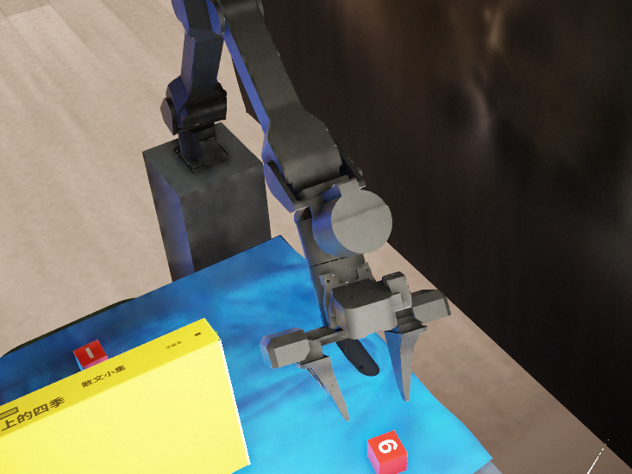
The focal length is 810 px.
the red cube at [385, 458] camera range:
79.6 cm
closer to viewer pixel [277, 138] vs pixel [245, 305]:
Pixel [277, 138]
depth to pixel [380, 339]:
95.0 cm
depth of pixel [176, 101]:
111.9 cm
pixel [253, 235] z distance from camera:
130.5 cm
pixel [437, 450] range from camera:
83.6 cm
